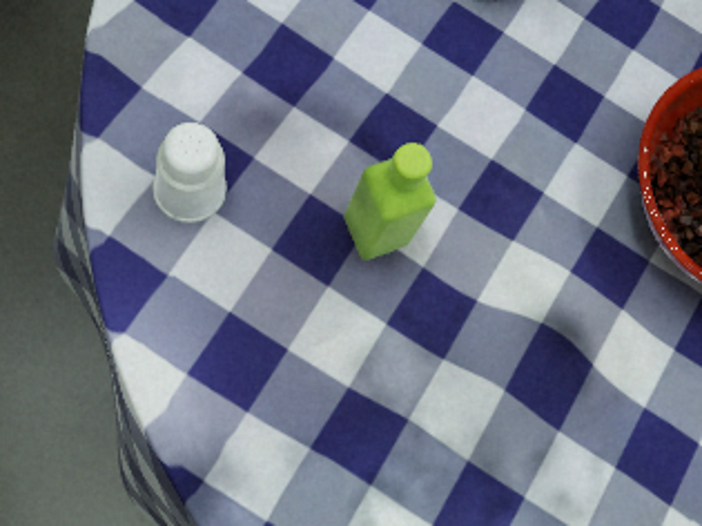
The estimated depth of the dark brown chunks at column 680, row 203 from the camera is 68cm.
Going straight from the white shaker bottle at column 186, row 148 to the dark brown chunks at column 680, row 203 covers 31cm.
The spot at pixel column 277, row 148 has a depth from the camera of 68cm.
The scene depth at the white shaker bottle at column 186, row 148 is 60cm.
The z-distance from the camera to the spot at pixel column 335, row 308 is 66cm.
From where the picture was taken, the green bottle at column 375, row 226 is about 61cm away.
